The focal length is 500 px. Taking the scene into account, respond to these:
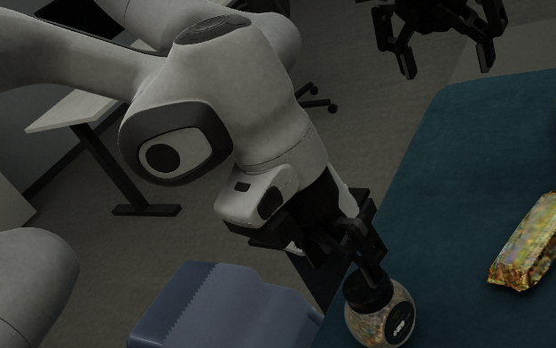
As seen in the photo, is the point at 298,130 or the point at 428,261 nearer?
the point at 298,130

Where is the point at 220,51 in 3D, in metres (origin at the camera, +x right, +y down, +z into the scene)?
(-0.049, -0.104, 0.429)

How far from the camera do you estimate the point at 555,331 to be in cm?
60.6

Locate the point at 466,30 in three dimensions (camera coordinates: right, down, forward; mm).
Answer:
(208, -158, 554)

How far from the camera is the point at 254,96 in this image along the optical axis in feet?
1.470

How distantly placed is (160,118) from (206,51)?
0.075 meters

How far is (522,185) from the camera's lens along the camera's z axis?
81.3 centimetres

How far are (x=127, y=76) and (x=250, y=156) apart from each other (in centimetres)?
18.2

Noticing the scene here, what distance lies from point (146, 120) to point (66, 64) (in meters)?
0.149

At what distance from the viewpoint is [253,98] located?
0.448 metres

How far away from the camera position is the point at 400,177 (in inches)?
38.21

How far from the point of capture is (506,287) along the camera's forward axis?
683 millimetres

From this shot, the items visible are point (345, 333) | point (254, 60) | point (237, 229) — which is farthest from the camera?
point (345, 333)

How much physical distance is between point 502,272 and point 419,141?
41.1 cm

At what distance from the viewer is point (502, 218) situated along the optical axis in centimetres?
77.9

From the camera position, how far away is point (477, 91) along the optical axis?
1.083 meters

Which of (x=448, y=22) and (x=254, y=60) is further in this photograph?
(x=448, y=22)
